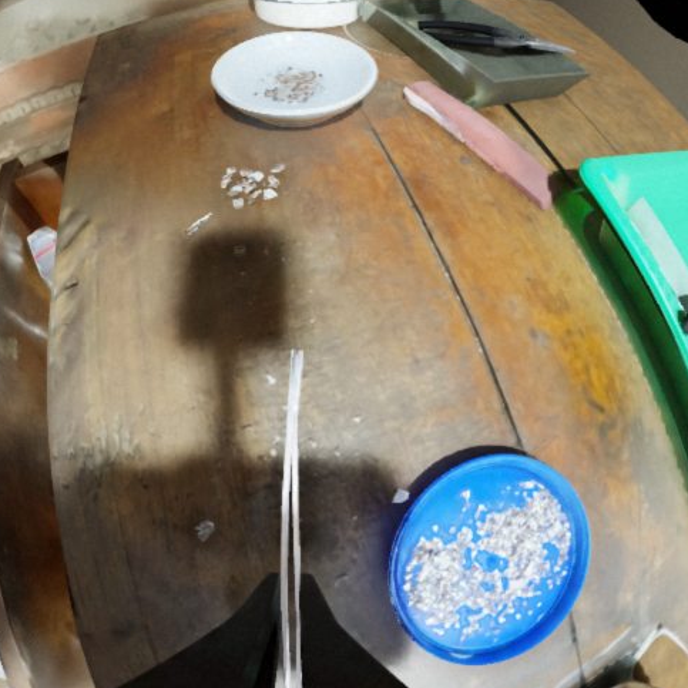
The sideways and vertical offset from the gripper's axis to the white bowl located at (244, 66) is 38 mm to the left and 227 mm up.
In the pointing direction, the distance still to close between the jaws and the pink slab located at (489, 146) is 129 mm.
With the gripper as reference, the pink slab located at (489, 146) sits to the right.
